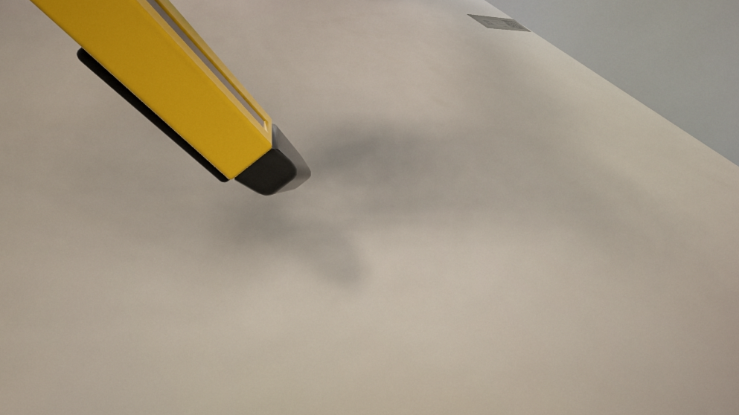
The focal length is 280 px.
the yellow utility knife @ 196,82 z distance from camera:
5.1 centimetres
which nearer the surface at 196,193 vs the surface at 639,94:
the surface at 196,193
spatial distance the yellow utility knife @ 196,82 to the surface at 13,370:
11.0 centimetres
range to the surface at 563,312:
13.6 centimetres
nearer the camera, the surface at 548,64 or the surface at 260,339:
the surface at 260,339
